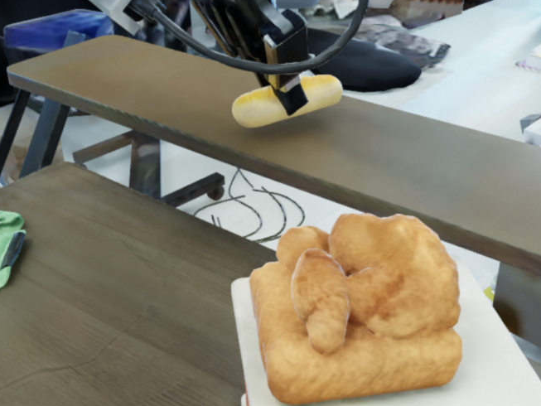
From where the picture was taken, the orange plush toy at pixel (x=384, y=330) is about 342mm away.
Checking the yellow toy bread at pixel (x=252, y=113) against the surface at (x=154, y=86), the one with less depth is the yellow toy bread at pixel (x=252, y=113).
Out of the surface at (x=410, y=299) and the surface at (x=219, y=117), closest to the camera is the surface at (x=410, y=299).
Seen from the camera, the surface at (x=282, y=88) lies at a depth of 552mm.
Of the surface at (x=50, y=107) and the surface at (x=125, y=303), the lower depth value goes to the surface at (x=125, y=303).
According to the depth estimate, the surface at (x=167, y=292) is 612mm from the camera.
